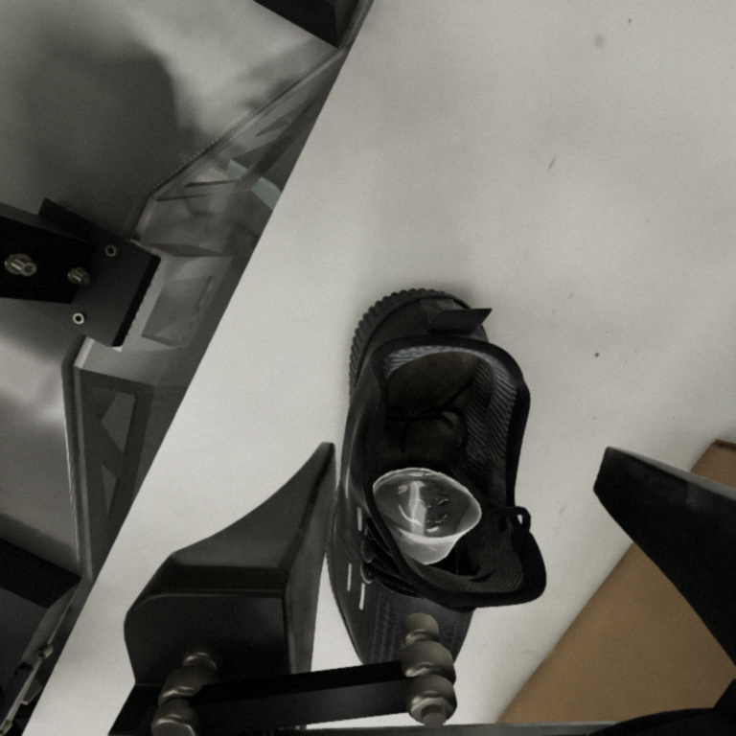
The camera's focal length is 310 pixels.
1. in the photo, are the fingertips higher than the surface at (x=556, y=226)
No
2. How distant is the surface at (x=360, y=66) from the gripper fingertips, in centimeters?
23.6 centimeters
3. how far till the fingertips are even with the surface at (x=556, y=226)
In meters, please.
0.118 meters
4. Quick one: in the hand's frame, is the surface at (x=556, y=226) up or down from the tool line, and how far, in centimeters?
9.8 centimeters up
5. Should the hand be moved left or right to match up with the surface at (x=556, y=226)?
Right
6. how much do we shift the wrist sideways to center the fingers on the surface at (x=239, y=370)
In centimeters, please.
12.4 centimeters to the left
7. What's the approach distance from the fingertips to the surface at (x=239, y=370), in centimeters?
10.3 centimeters
